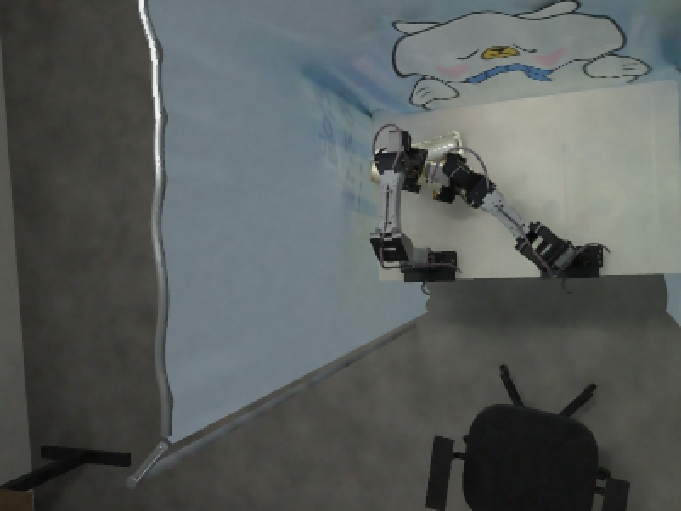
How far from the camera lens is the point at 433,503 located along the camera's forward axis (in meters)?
2.17

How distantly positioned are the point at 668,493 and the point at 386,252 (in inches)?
70.09

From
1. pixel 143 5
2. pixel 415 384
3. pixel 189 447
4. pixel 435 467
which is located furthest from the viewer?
pixel 415 384

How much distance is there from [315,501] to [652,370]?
175.2 centimetres

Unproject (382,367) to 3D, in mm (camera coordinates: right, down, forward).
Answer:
(209, 543, 2963)

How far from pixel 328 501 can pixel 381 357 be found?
81.1 cm

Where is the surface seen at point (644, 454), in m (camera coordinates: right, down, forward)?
(1.289, 0.841, 2.528)

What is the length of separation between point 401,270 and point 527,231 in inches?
25.36

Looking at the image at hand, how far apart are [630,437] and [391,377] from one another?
1083 millimetres

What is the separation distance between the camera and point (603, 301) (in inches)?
100.99

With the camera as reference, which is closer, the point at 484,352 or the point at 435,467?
the point at 435,467

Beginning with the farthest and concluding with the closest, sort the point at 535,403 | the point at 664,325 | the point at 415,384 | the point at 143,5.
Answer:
the point at 415,384 → the point at 535,403 → the point at 664,325 → the point at 143,5

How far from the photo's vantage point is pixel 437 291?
2843 mm

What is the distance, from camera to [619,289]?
8.333 feet

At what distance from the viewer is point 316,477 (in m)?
3.13

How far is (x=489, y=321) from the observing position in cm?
275.5

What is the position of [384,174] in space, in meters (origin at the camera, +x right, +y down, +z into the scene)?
(0.125, -0.228, 1.712)

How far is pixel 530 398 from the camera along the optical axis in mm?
2699

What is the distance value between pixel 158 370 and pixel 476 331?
1.93 m

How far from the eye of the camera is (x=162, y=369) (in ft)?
3.62

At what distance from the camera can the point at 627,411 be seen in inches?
100.26

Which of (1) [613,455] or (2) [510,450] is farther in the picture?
(1) [613,455]

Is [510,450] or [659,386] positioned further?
[659,386]
